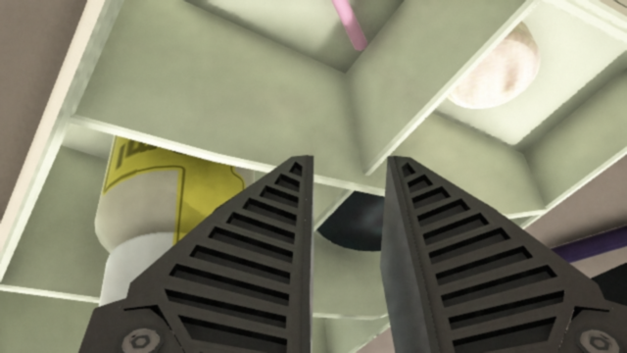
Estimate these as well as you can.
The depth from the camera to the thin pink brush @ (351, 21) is 19 cm.
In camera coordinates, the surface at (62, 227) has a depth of 20 cm.
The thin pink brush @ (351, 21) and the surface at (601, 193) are 15 cm apart.
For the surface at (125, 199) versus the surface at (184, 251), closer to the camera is the surface at (184, 251).
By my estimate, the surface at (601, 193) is 27 cm from the camera.
